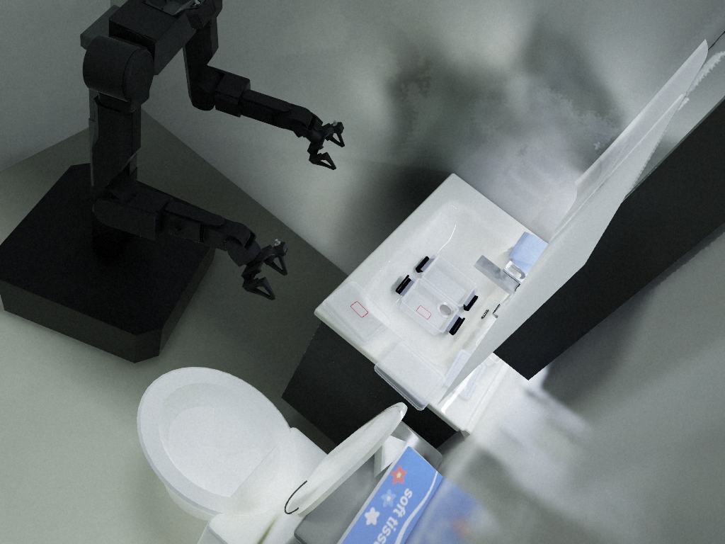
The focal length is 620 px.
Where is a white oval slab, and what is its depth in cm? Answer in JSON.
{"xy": [362, 440], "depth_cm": 149.4}
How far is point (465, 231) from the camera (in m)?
2.058
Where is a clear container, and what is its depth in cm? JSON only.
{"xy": [420, 295], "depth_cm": 194.1}
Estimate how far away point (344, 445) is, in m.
1.620
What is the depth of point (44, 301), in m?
2.043
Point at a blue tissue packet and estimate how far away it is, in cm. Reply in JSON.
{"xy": [406, 474], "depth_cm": 147.0}
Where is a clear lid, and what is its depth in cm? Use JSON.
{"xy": [426, 385], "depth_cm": 157.7}
